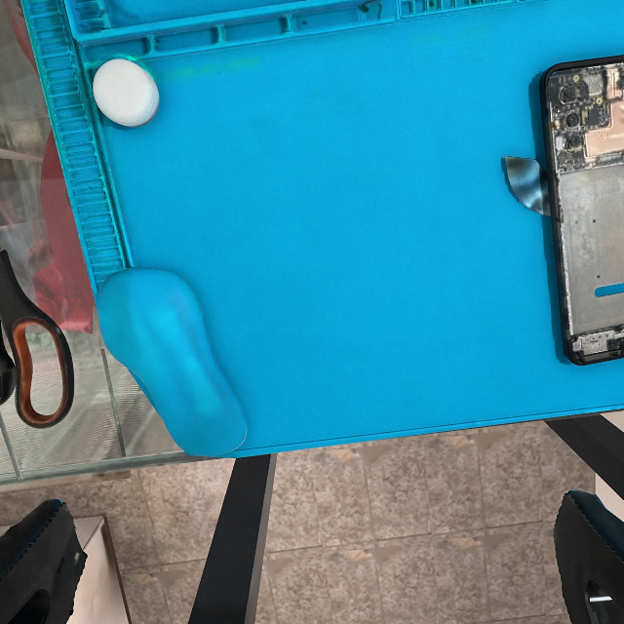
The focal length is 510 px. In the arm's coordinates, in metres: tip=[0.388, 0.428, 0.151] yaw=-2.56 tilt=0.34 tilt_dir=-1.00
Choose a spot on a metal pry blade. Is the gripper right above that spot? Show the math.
Metal pry blade: pixel (531, 172)
Where the gripper would land: (313, 296)
Offset right in the picture ≈ 0.124 m
Offset up in the picture ≈ 0.069 m
Picture right, in the arm's axes = (cos(yaw), sin(yaw)) = (cos(-2.56), sin(-2.56)) = (-0.836, -0.549)
Picture up, in the arm's axes = (-sin(yaw), cos(yaw)) = (0.549, -0.836)
Move = offset right × picture right + offset up × picture up = 0.124 × (-0.836, -0.549) + 0.069 × (0.549, -0.836) = (-0.066, -0.126) m
Target = tip + move = (0.388, 0.428) + (-0.066, -0.126) = (0.322, 0.302) m
Length of the move = √((-0.066)² + (-0.126)²) = 0.142 m
Lined up (within 0.02 m)? 0.142 ≥ 0.02, so no
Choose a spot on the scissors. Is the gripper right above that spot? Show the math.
Scissors: pixel (11, 290)
Where the gripper would land: (313, 296)
Offset right in the picture ≈ -0.177 m
Offset up in the picture ≈ 0.007 m
Picture right, in the arm's axes = (cos(yaw), sin(yaw)) = (cos(-2.56), sin(-2.56)) = (-0.836, -0.549)
Picture up, in the arm's axes = (-sin(yaw), cos(yaw)) = (0.549, -0.836)
Move = offset right × picture right + offset up × picture up = -0.177 × (-0.836, -0.549) + 0.007 × (0.549, -0.836) = (0.152, 0.091) m
Target = tip + move = (0.388, 0.428) + (0.152, 0.091) = (0.540, 0.519) m
Length of the move = √(0.152² + 0.091²) = 0.177 m
Lined up (within 0.02 m)? 0.177 ≥ 0.02, so no
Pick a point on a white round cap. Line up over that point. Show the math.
White round cap: pixel (135, 86)
Where the gripper would land: (313, 296)
Offset right in the picture ≈ -0.090 m
Offset up in the picture ≈ 0.116 m
Picture right, in the arm's axes = (cos(yaw), sin(yaw)) = (cos(-2.56), sin(-2.56)) = (-0.836, -0.549)
Picture up, in the arm's axes = (-sin(yaw), cos(yaw)) = (0.549, -0.836)
Move = offset right × picture right + offset up × picture up = -0.090 × (-0.836, -0.549) + 0.116 × (0.549, -0.836) = (0.139, -0.048) m
Target = tip + move = (0.388, 0.428) + (0.139, -0.048) = (0.527, 0.380) m
Length of the move = √(0.139² + (-0.048)²) = 0.147 m
Lined up before the move (within 0.02 m)? 0.147 ≥ 0.02, so no
